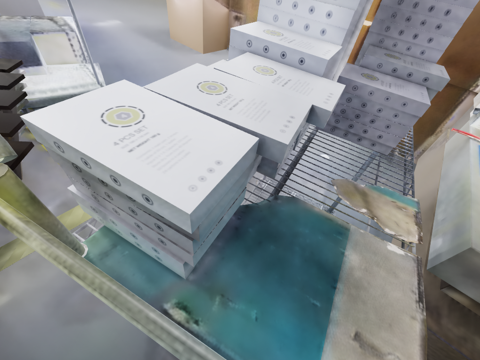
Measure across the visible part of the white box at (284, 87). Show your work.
Physical size: about 19.3 cm
Edges: (221, 63), (335, 107)
Apparent size = sqrt((335 - 221)^2 + (107 - 63)^2) = 122 px
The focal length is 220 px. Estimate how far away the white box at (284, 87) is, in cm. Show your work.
Depth = focal length * physical size / apparent size = 220 * 19.3 / 122 = 34.8 cm
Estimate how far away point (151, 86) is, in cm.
27.0
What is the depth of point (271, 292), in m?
0.288
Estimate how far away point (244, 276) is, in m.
0.298
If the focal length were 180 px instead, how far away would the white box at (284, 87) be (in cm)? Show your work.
Depth = focal length * physical size / apparent size = 180 * 19.3 / 122 = 28.5 cm
